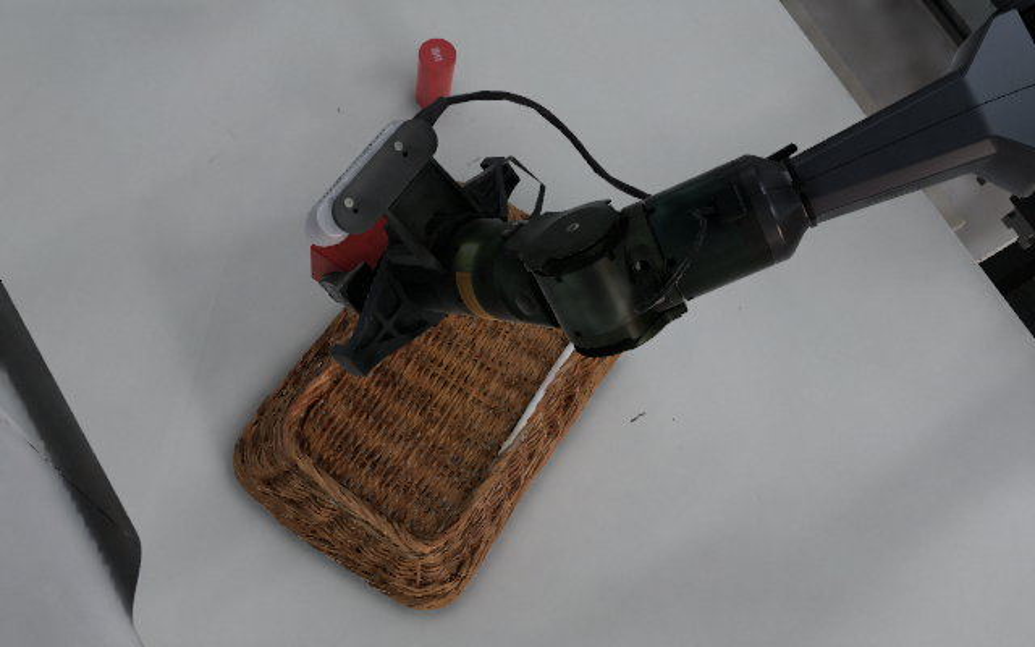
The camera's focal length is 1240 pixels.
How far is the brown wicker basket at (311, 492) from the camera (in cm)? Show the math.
Actual size ≈ 18.6 cm
Edge pixels: (310, 346), (527, 490)
Apparent size = √((527 - 310)² + (490 - 346)²) = 260 px
Depth = focal length × actual size / apparent size = 1240 × 18.6 / 260 = 88.7 cm
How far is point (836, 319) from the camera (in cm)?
97.6
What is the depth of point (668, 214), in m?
0.608
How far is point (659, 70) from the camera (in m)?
1.033
